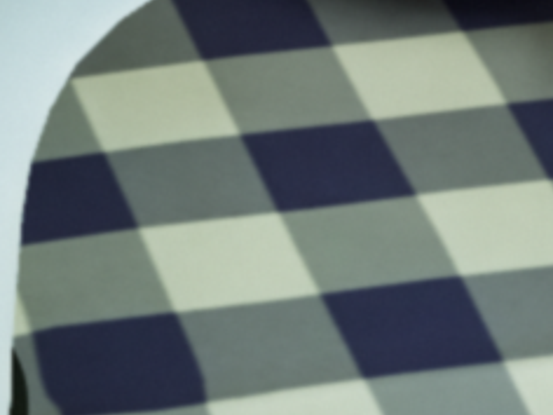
Input: Looking at this photo, what's the depth of the point at (535,181), in m?
Output: 1.34
Input: Now find how far the point at (472,252) is from the point at (48,198). (Unit: m)
Output: 0.12
Input: Give the depth of the point at (48,198) relative to the camera. (Unit: m)
Output: 1.33
